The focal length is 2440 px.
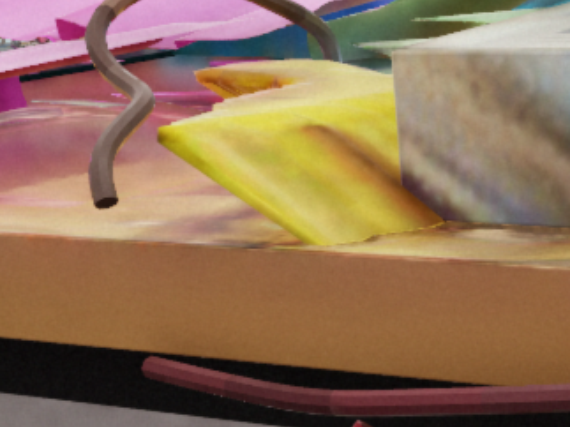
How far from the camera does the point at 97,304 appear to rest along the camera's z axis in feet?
1.777

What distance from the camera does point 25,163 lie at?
2.207 feet

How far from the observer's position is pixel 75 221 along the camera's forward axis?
0.564 m

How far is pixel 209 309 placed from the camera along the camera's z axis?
521 mm

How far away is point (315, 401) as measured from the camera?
0.474 m

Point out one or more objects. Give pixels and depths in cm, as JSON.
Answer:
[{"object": "small off-white carton", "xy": [553, 117], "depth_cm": 49.3}]

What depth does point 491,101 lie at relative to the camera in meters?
0.502

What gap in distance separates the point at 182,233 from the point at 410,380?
0.278ft

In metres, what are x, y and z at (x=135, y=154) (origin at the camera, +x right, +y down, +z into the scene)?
(-0.041, -0.016, 0.672)

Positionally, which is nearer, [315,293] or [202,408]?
[315,293]

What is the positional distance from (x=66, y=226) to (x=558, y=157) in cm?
12.4

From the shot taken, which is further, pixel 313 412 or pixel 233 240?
pixel 233 240

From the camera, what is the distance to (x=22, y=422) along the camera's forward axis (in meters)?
1.466

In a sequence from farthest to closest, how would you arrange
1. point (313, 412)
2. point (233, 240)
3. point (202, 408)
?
point (202, 408), point (233, 240), point (313, 412)

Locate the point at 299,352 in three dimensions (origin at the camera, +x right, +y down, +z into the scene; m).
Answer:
(0.003, 0.029, 0.507)

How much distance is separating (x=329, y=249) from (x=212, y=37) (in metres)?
0.261

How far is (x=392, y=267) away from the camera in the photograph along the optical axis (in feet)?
1.597

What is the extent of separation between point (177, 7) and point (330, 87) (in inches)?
9.03
